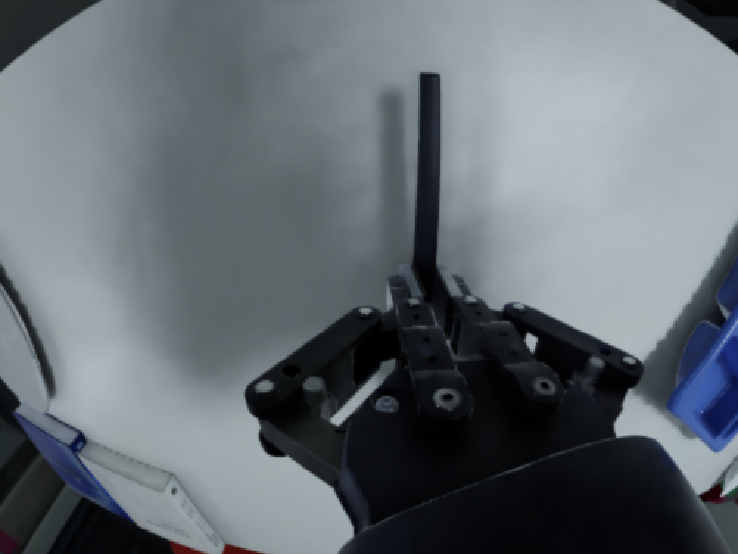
Give me the depth of the black handled knife at pixel column 427, row 114.
a) 27 centimeters
b) 13 centimeters
b) 13 centimeters
Give me the depth of the blue book at pixel column 56, row 453.
a) 11 centimeters
b) 18 centimeters
c) 31 centimeters
c) 31 centimeters
Give me the depth of the white book at pixel column 161, row 517.
a) 33 centimeters
b) 64 centimeters
c) 17 centimeters
a) 33 centimeters
Give me the depth of point column 270, row 151.
a) 17 centimeters
b) 11 centimeters
c) 25 centimeters
a) 17 centimeters
